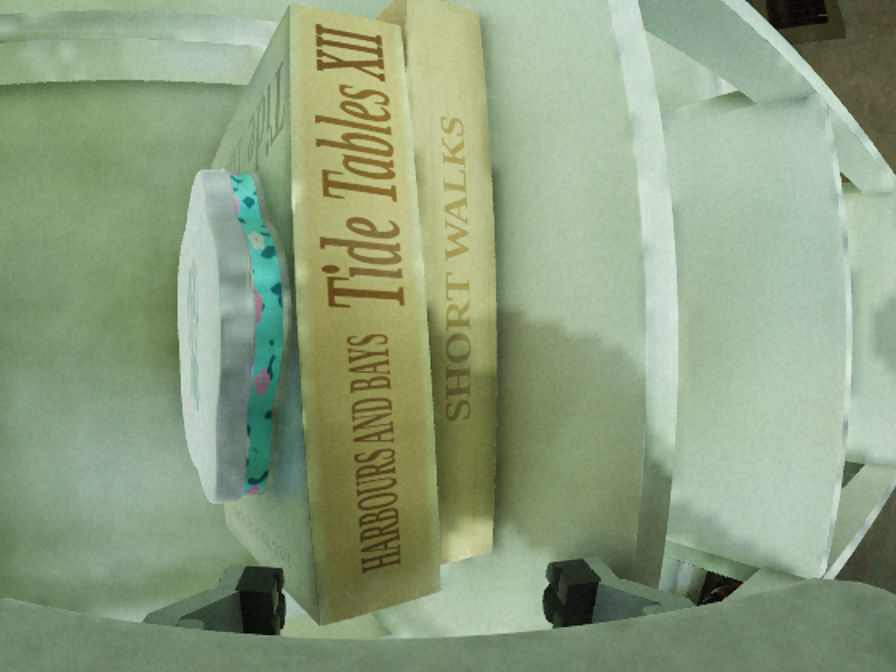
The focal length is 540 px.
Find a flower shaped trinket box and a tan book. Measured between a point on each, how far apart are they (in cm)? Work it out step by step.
Flower shaped trinket box: pixel (248, 215), depth ≈ 15.8 cm
Tan book: pixel (344, 120), depth ≈ 14.8 cm
Gap in the image plane ≈ 4.0 cm
Depth gap = 15.8 - 14.8 = 1.0 cm
Straight-line distance = √(gap in the image plane² + depth gap²) = √(4.0² + 1.0²) = 4.1 cm
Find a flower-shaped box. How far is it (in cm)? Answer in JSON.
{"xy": [221, 279], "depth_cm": 13.4}
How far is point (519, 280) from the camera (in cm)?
16.9
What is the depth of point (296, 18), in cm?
14.2
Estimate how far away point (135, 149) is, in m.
0.25
